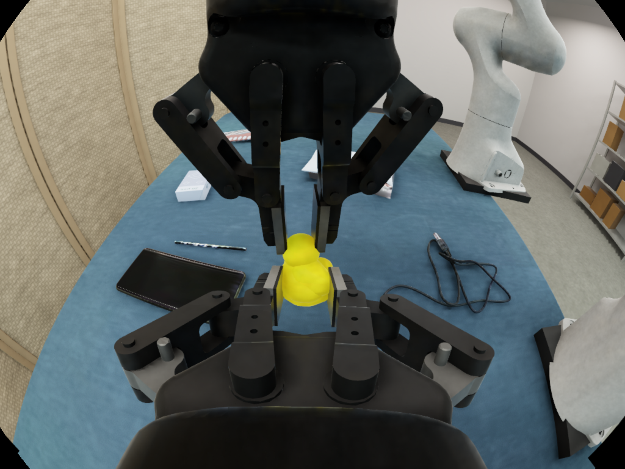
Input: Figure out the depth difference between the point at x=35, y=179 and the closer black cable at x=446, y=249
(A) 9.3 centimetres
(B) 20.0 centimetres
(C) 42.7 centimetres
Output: A
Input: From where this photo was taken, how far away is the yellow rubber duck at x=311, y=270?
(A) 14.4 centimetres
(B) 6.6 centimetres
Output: A
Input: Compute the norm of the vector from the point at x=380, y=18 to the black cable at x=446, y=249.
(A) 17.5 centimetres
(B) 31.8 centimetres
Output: B
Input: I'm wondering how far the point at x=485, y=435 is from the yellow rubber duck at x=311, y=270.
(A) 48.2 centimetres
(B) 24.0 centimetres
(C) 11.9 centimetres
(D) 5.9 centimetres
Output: B
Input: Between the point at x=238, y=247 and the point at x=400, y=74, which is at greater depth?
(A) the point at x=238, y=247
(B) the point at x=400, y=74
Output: A
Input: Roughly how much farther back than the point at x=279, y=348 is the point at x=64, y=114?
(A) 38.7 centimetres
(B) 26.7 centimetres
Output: A
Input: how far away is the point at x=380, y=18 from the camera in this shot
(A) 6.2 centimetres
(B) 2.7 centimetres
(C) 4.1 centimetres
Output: A
